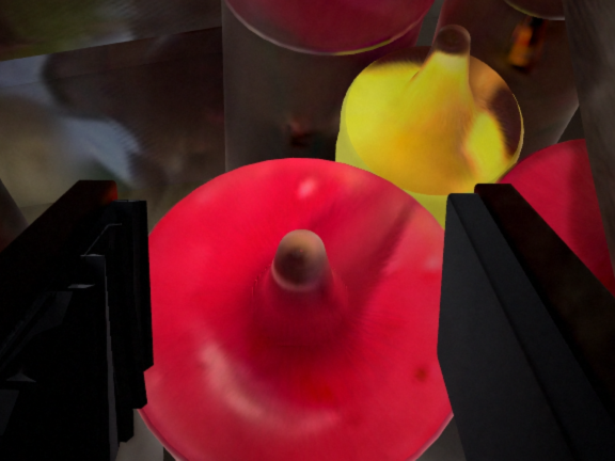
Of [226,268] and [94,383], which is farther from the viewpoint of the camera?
[226,268]

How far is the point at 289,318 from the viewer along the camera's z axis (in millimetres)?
120

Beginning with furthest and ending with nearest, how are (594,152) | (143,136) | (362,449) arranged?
1. (143,136)
2. (362,449)
3. (594,152)

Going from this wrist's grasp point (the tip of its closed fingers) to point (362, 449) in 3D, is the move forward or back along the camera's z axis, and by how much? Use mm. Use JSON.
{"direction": "forward", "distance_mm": 38}

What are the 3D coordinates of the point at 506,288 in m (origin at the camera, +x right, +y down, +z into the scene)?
(0.015, 0.004, 0.062)

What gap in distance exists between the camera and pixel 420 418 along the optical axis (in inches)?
5.05

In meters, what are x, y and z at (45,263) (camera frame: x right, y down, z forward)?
(-0.020, 0.003, 0.065)

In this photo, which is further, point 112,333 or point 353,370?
point 353,370

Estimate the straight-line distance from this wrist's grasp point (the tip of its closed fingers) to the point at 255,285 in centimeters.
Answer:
4.2

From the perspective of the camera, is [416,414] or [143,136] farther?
[143,136]

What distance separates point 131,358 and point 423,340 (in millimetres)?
65

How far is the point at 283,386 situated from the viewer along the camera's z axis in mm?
127

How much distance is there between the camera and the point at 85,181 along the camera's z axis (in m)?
0.084

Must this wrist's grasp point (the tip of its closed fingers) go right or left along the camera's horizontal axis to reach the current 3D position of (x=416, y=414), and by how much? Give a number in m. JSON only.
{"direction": "right", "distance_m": 0.018}

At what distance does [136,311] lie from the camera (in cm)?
8.2

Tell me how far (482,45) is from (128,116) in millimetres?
140

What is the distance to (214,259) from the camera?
0.137 metres

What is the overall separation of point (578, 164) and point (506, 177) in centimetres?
1.4

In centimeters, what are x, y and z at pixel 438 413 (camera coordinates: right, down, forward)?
(2.0, 2.9, 12.9)

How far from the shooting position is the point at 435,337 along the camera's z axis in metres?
0.133

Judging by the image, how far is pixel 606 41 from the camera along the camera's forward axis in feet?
0.387

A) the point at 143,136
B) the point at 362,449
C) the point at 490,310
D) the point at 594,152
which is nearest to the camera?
the point at 490,310

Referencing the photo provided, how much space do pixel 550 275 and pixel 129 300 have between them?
0.124ft

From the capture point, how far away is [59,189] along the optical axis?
1.057 ft

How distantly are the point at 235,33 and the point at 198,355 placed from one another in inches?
3.66

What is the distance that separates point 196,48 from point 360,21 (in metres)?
0.107

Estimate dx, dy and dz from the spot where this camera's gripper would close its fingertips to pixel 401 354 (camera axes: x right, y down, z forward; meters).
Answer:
(0.016, 0.015, 0.043)
